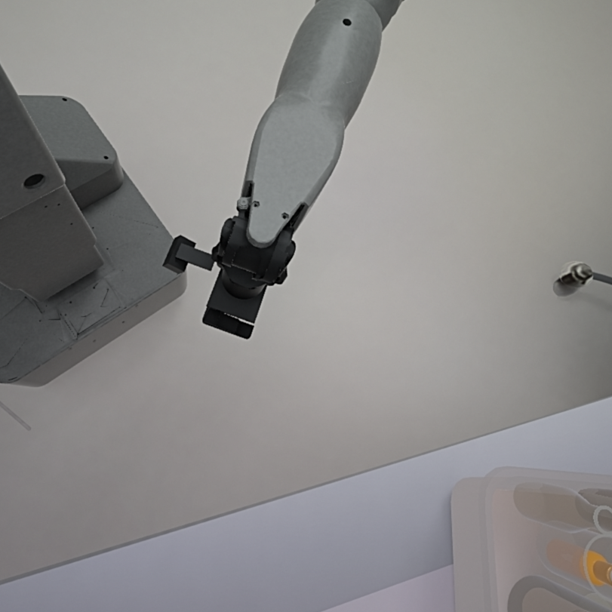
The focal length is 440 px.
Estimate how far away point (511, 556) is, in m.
0.46
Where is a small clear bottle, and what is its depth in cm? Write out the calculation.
Pixel: (537, 500)
Edge pixels: (559, 529), (572, 489)
Span in pixels = √((572 - 559)² + (529 - 489)²) = 42 px
Actual span ≈ 3.9 cm
Depth = focal length · actual span / span in pixels = 440 · 3.9 / 42 = 40.9 cm
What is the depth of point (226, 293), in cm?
56.0
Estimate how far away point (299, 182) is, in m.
0.43
